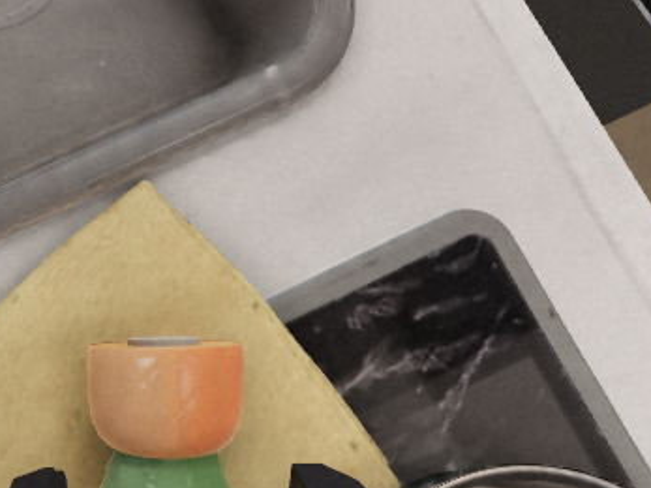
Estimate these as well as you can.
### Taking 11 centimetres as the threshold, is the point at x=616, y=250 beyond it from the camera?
Yes.

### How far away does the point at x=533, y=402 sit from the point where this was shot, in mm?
219 millimetres.

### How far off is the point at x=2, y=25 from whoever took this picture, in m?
0.254 metres.

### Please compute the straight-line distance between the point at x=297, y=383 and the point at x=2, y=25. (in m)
0.188 metres.

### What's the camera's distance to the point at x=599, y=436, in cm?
22.3 centimetres.

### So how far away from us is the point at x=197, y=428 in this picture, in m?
0.148 metres.

